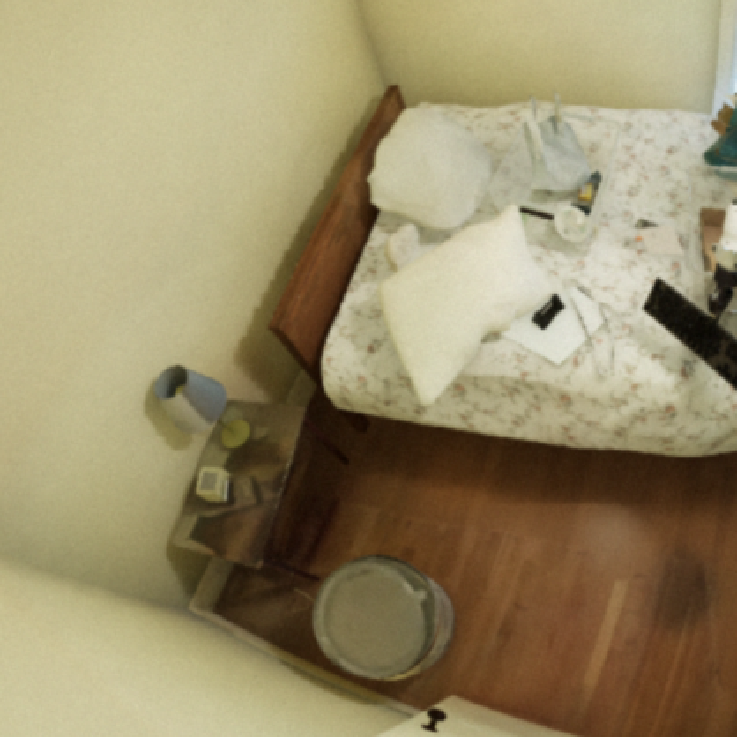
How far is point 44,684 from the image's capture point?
70.4cm

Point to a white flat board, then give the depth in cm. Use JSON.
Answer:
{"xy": [538, 339], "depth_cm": 173.3}

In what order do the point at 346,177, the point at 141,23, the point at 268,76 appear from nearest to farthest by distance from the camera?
the point at 141,23 < the point at 268,76 < the point at 346,177

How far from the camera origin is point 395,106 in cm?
248.3

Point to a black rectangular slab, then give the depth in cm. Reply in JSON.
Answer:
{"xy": [665, 304], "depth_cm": 142.4}

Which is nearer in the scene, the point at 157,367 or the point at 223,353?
the point at 157,367

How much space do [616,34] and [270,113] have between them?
1.692 m

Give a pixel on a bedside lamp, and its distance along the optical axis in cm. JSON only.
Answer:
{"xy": [203, 395], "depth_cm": 177.2}

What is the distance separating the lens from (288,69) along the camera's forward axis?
2057 mm

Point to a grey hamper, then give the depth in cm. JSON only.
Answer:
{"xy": [392, 596], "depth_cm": 175.6}

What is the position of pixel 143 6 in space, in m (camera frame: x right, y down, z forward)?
(-0.714, -1.129, 1.337)

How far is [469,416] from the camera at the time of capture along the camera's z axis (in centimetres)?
189.0

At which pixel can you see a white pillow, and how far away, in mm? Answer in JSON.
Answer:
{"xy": [439, 152], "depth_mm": 2087}

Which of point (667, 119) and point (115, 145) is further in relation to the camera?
point (667, 119)

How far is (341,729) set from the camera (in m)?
1.295

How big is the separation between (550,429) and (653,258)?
0.727 metres

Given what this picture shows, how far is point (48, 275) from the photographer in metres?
1.344

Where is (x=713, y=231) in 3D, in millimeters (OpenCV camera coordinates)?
(1316, -497, 1732)

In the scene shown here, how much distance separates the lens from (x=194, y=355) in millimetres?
1985

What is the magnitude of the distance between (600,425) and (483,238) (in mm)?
739

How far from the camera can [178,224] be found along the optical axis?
5.777ft

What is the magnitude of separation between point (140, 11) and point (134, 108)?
32.5 cm
